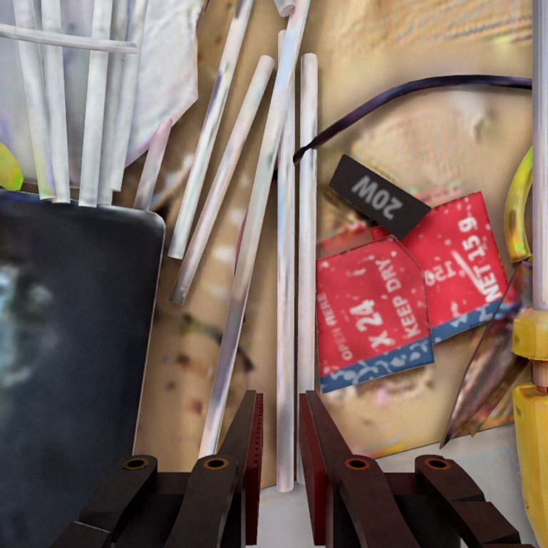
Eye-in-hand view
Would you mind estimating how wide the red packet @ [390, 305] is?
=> My estimate is 5.1 cm.
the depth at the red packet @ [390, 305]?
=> The red packet @ [390, 305] sits about 18.9 cm away.
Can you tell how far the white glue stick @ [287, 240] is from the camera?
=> Roughly 18.8 cm from the viewpoint.
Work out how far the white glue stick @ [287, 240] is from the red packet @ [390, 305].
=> They're about 5.5 cm apart.
